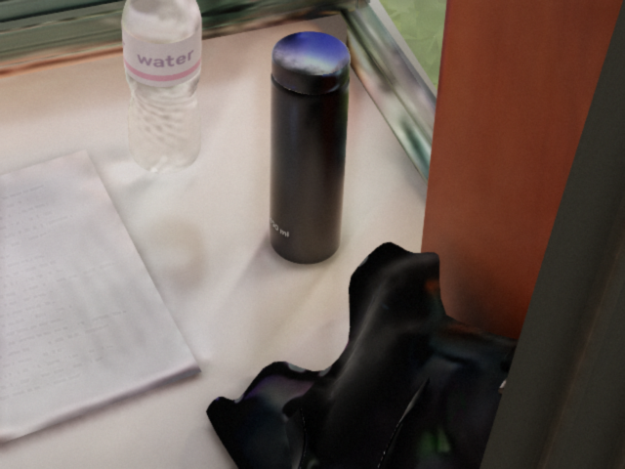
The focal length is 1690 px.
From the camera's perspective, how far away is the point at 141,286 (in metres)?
1.433

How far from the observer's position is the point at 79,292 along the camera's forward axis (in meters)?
1.426

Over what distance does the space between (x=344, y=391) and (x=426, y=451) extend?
101 mm

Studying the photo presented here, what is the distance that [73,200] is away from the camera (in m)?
1.496

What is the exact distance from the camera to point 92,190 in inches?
59.25

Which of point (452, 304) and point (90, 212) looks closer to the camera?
point (452, 304)

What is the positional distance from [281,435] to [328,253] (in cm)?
23.7

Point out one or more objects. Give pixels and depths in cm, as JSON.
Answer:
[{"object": "black thermos", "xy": [306, 195], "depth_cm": 140.9}, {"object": "clear water bottle", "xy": [169, 123], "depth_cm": 149.4}]

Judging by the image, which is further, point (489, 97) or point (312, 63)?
point (312, 63)

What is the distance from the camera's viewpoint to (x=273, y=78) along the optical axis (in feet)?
4.456

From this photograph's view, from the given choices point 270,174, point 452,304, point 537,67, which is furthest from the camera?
point 270,174

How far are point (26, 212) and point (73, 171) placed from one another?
61 mm

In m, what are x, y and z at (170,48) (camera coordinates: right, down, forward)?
(-0.120, -0.157, 1.432)

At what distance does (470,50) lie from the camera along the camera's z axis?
117.8cm

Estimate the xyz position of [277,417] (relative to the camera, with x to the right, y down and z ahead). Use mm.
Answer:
(-26, 139, 1280)

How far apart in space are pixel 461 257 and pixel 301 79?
19.1 cm

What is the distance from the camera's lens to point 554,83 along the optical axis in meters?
1.059

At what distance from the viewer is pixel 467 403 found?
1.141 m
